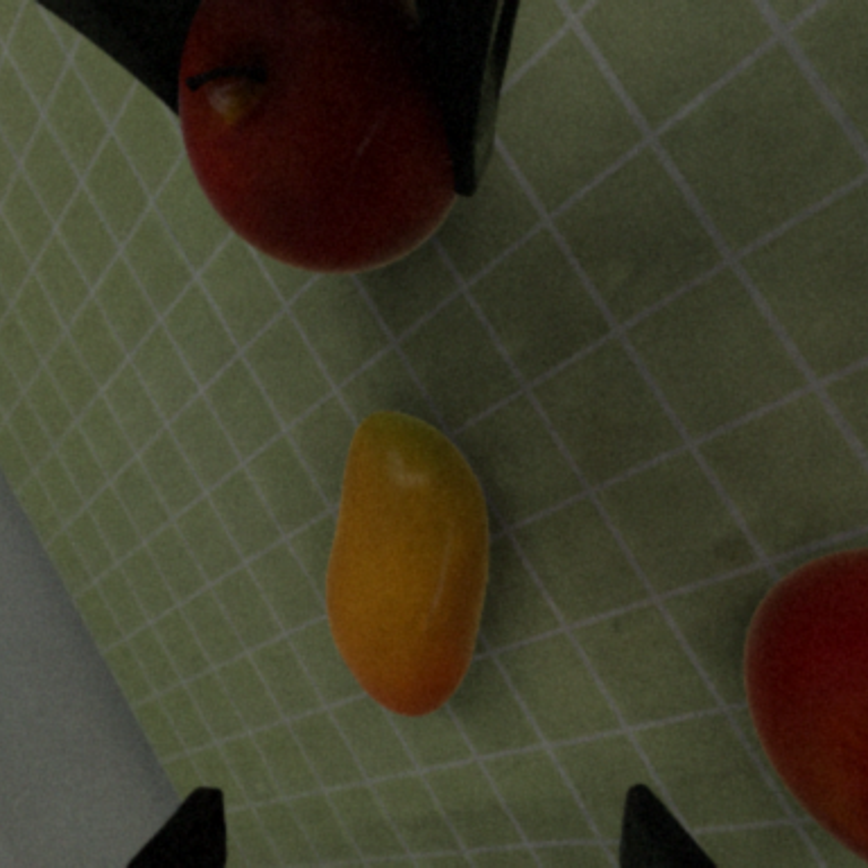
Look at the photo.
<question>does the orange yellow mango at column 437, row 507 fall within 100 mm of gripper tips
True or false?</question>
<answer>true</answer>
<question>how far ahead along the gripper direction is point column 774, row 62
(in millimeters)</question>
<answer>60 mm</answer>
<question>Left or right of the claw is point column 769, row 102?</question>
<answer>right</answer>
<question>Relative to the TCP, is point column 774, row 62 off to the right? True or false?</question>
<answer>true</answer>
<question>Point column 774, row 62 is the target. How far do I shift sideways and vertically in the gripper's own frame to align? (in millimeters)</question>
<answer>right: 103 mm / up: 191 mm</answer>
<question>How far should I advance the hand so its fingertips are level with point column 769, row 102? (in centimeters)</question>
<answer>6.1 cm</answer>
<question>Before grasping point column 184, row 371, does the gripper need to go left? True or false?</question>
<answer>true</answer>
